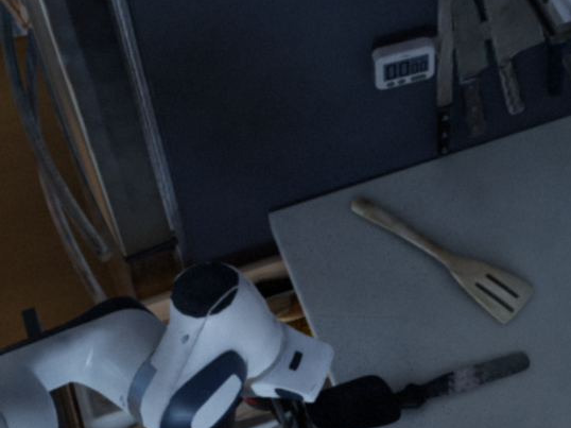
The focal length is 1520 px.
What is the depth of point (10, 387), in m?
1.356
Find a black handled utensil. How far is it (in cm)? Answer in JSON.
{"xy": [338, 407], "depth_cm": 182.4}
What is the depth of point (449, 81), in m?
2.055
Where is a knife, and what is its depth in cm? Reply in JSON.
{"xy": [444, 76], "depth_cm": 204.4}
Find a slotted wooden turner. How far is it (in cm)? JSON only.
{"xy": [461, 271], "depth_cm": 205.4}
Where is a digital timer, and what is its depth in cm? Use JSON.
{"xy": [387, 69], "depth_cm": 195.7}
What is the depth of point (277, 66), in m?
1.941
